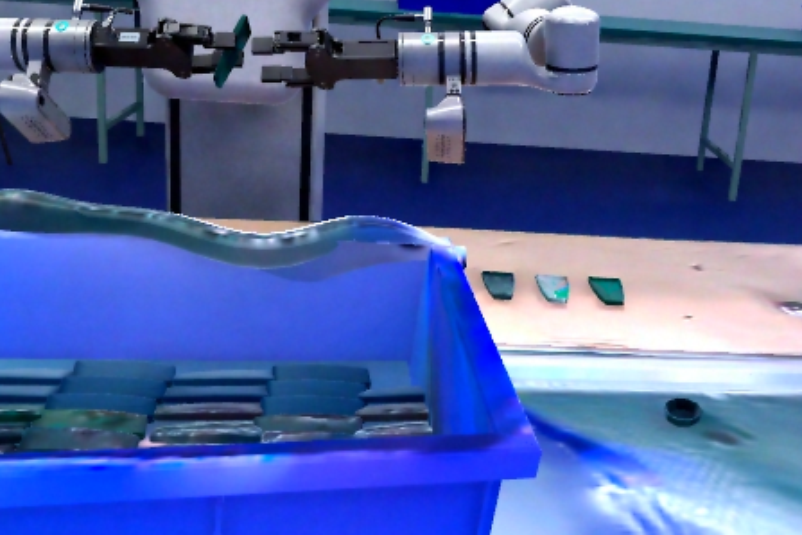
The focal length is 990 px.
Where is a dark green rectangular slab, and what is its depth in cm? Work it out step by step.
Position in the image: (217, 78)
Edges: (215, 85), (248, 19)
Apparent span = sqrt((248 - 215)**2 + (85 - 19)**2) = 74 px
Physical span ~ 8.4 cm
Distance from the camera = focal length * physical span / apparent span = 990 * 8.4 / 74 = 112.4 cm
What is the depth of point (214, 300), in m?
0.862
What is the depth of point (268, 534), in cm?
52.1
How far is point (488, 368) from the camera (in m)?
0.612
